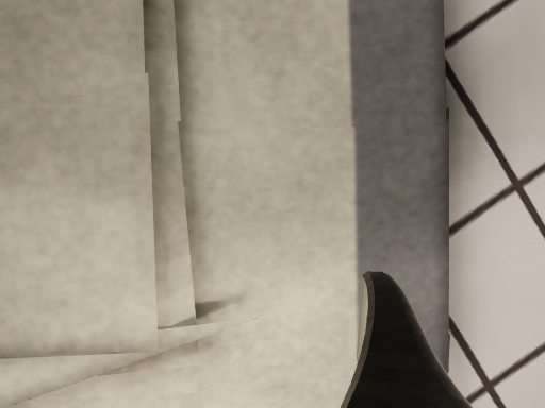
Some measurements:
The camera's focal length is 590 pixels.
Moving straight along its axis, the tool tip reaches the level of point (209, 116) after 5 cm.
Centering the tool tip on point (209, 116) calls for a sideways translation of 6 cm to the left.
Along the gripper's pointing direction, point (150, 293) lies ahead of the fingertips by 3 cm.
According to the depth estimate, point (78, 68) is 14 cm from the camera.
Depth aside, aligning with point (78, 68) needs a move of 9 cm to the left and 4 cm up.
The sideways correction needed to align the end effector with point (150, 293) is 7 cm to the left.
